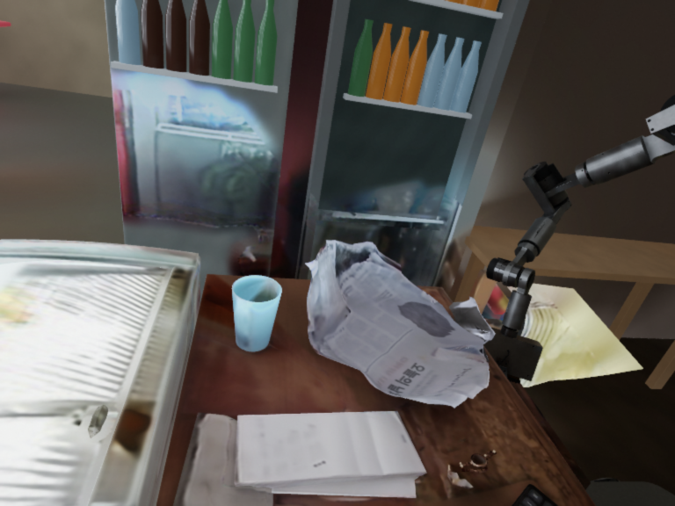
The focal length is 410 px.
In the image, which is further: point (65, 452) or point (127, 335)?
point (127, 335)

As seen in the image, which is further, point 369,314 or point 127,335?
point 369,314

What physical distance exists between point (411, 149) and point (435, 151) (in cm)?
9.0

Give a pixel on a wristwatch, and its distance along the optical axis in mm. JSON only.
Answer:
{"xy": [482, 461], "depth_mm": 572}

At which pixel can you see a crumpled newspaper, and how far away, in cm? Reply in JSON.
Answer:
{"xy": [359, 331], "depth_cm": 79.2}

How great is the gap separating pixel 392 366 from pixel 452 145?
39.69 inches

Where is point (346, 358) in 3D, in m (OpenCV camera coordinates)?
(0.016, 0.183, 0.717)

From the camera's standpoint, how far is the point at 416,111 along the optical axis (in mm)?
1400

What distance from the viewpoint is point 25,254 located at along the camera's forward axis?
67.1 cm

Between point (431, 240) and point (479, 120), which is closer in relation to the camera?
point (479, 120)

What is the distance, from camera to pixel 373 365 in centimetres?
71.7

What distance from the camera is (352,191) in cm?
150.6

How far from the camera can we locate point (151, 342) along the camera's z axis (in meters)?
0.55

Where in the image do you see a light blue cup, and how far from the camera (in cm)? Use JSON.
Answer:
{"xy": [261, 313], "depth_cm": 65.0}

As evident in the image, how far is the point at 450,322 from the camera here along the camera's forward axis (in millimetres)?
841

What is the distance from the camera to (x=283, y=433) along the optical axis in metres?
0.55

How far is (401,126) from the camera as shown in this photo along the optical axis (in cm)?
141.6

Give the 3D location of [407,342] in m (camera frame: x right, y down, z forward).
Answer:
(0.133, 0.170, 0.788)

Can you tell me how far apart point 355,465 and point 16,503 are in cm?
35.1

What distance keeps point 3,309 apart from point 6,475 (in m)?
0.27
